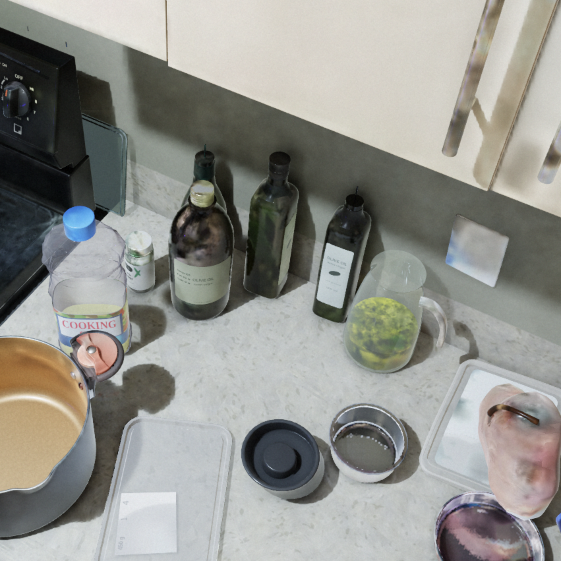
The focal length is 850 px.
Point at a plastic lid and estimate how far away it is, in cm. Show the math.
Pixel: (150, 469)
Opposite edges: (109, 486), (224, 500)
Size in pixels = √((224 − 109)² + (500 − 486)²) = 116 px
Real size ≈ 15.3 cm
Distance from the camera = focal length × real size / size in pixels = 850 × 15.3 / 116 = 112.1 cm
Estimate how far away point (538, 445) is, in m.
1.038
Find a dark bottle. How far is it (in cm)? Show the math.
Pixel: (199, 263)
Opposite edges: (168, 250), (233, 250)
Size in pixels = 233 − 168 = 65 px
Real size ≈ 9.5 cm
Distance from the camera = focal length × real size / size in pixels = 850 × 9.5 / 65 = 124.2 cm
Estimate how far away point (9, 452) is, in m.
1.144
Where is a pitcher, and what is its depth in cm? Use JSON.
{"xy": [389, 343], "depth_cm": 121.2}
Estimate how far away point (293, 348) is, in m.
1.294
